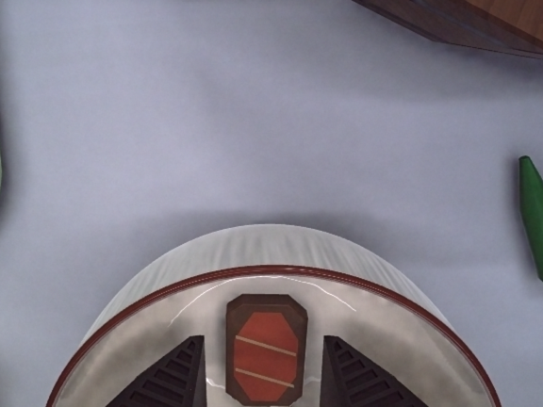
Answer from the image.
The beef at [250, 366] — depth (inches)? 6.4 in
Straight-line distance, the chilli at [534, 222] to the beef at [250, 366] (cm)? 10.4 cm
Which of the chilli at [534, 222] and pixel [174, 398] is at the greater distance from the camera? The chilli at [534, 222]
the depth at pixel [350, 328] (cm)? 16.6 cm
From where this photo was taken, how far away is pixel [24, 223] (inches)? 6.4 in
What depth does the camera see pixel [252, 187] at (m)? 0.161 m
